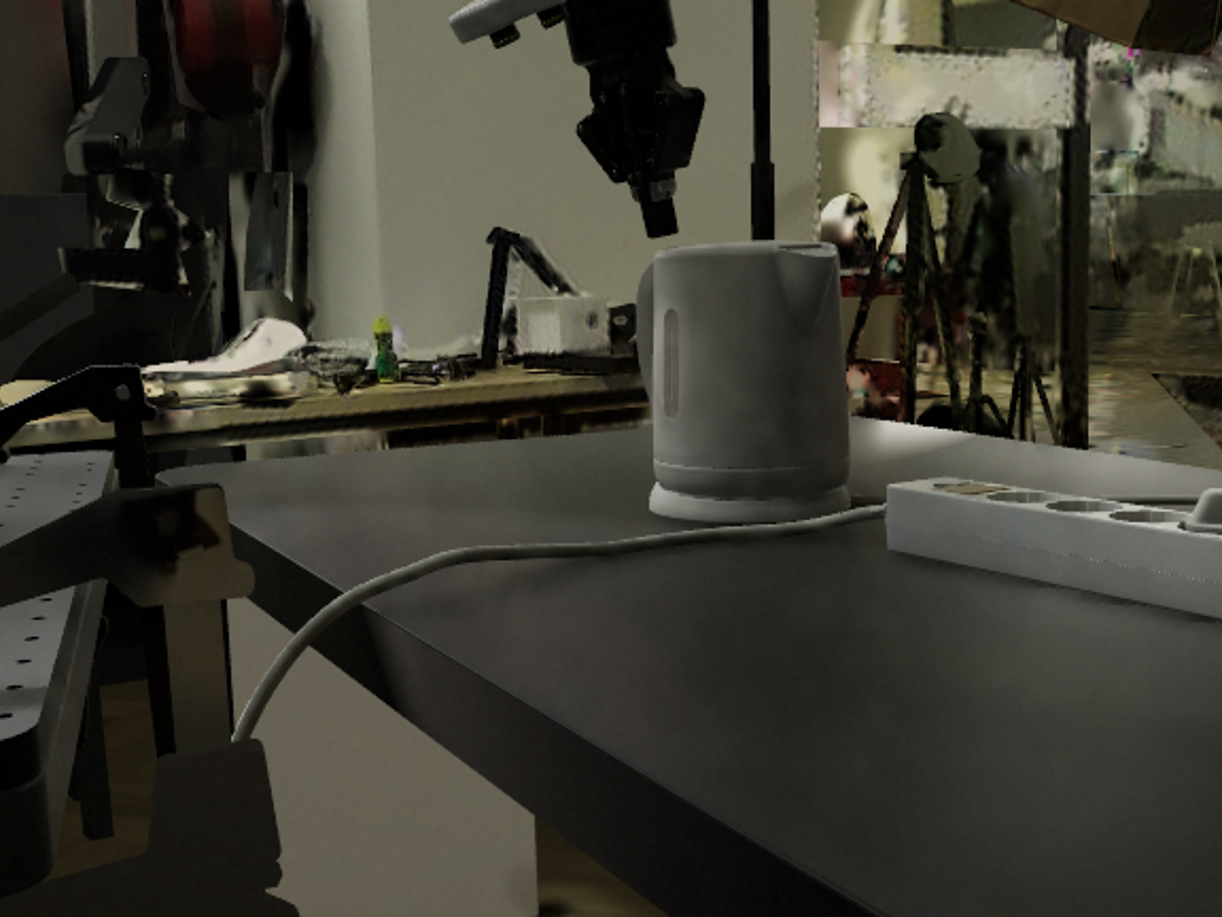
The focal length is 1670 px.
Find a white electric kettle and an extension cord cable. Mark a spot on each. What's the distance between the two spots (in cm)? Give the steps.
White electric kettle: pixel (749, 406), depth ~ 106.8 cm
Extension cord cable: pixel (656, 540), depth ~ 99.4 cm
Offset across the image ~ 10.2 cm
Depth offset = 106.8 - 99.4 = 7.4 cm
Distance = sqrt(offset across the image**2 + depth offset**2) = sqrt(10.2**2 + 7.4**2) = 12.6 cm
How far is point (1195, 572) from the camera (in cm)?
78.5
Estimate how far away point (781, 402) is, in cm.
107.0
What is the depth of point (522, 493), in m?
1.23
